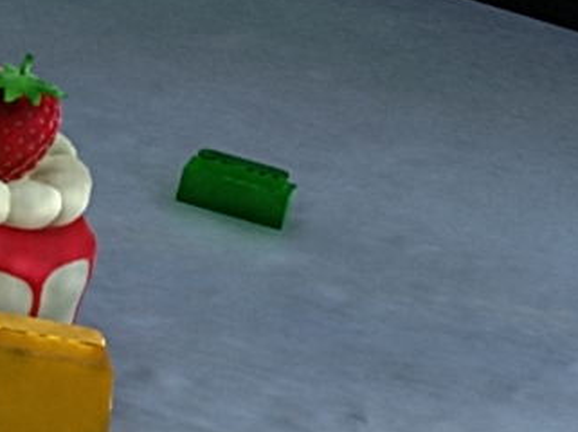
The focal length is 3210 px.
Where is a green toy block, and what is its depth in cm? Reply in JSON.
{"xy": [225, 189], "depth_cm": 91.0}
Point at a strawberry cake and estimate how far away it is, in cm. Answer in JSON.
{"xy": [0, 236], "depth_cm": 73.3}
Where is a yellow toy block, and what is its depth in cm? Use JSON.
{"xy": [47, 377], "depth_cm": 70.3}
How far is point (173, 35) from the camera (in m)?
1.103
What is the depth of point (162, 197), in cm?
91.5
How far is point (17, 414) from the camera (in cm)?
69.7
